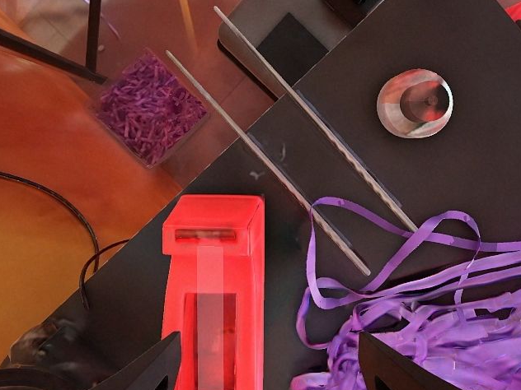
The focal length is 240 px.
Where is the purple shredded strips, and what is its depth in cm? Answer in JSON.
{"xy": [149, 134], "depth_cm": 78.1}
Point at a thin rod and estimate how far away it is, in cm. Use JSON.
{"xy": [280, 172], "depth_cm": 18.3}
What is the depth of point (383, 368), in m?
0.08
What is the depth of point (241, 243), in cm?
12.4
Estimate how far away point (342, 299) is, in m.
0.20
